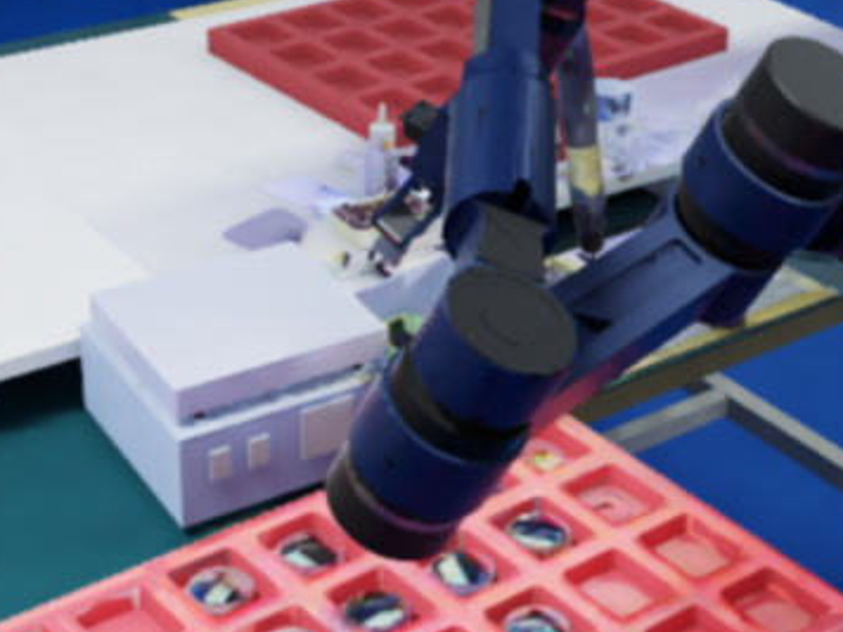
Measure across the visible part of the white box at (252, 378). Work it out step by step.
True span ≈ 27.1 cm
Opposite edges: (97, 420), (388, 343)
Span in pixels = sqrt((388 - 97)^2 + (420 - 343)^2) = 301 px
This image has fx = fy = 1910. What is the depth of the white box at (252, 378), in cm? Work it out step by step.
Depth = focal length * true span / span in pixels = 1910 * 27.1 / 301 = 172.0 cm
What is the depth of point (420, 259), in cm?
189.4
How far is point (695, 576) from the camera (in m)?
1.403
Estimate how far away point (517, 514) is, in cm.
144.2
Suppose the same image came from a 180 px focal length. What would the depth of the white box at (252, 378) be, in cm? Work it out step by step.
Depth = focal length * true span / span in pixels = 180 * 27.1 / 301 = 16.2 cm
